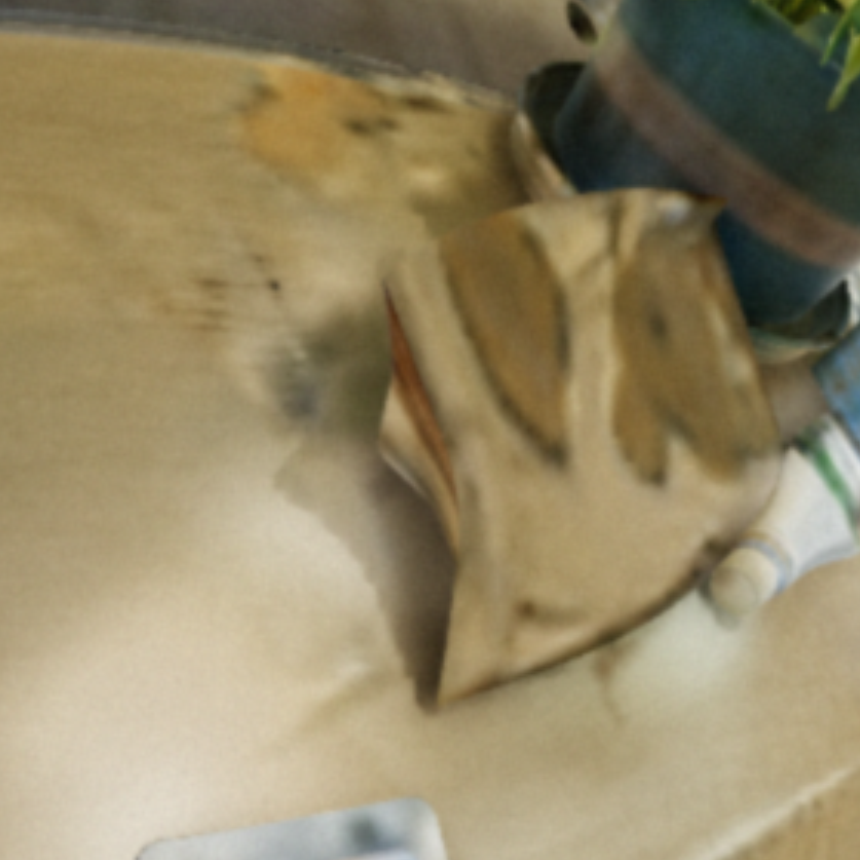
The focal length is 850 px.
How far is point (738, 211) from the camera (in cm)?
23.3
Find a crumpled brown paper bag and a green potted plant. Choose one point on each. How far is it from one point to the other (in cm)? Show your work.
Crumpled brown paper bag: at (621, 414), depth ≈ 20.6 cm
Green potted plant: at (722, 26), depth ≈ 19.6 cm
Difference in the image plane ≈ 11.9 cm
Depth difference = 20.6 - 19.6 = 1.0 cm
Distance = √(difference in the image plane² + depth difference²) = √(11.9² + 1.0²) = 11.9 cm
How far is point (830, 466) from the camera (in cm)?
24.9
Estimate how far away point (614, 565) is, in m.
0.19
